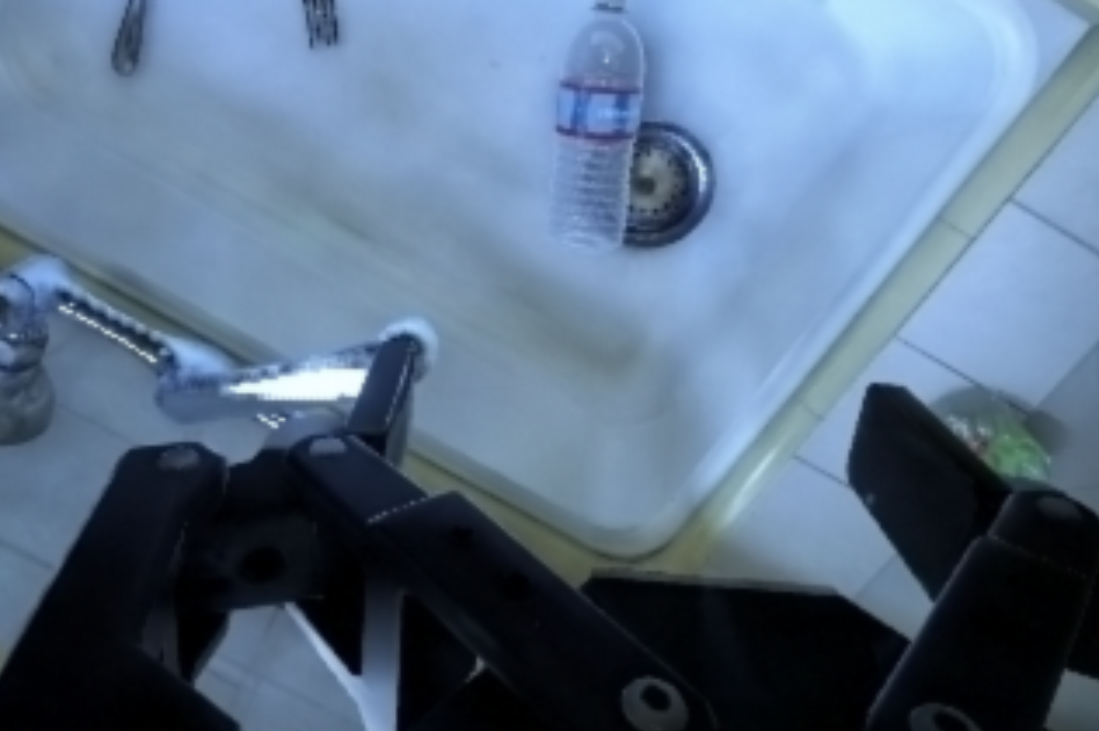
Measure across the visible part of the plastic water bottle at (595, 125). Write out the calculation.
Real size ≈ 18.9 cm
Opposite edges: (580, 250), (610, 7)
Size in pixels = √((610 − 580)² + (250 − 7)²) = 245 px
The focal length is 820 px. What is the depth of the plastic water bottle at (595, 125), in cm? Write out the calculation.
Depth = focal length × real size / size in pixels = 820 × 18.9 / 245 = 63.3 cm
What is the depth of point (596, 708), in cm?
7.0
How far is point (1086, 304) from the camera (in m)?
0.52
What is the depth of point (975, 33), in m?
0.52
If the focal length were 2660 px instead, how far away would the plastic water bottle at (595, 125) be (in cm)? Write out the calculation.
Depth = focal length × real size / size in pixels = 2660 × 18.9 / 245 = 205.2 cm
